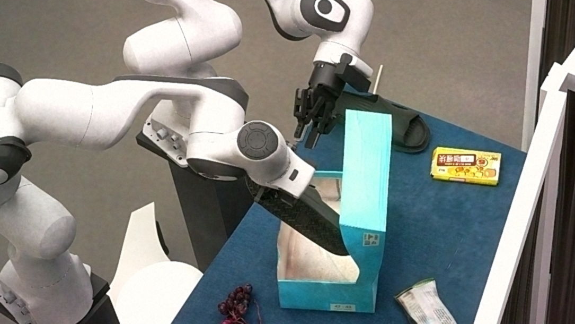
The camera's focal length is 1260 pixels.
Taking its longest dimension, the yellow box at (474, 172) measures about 0.15 m.
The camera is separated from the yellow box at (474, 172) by 2.81 m.
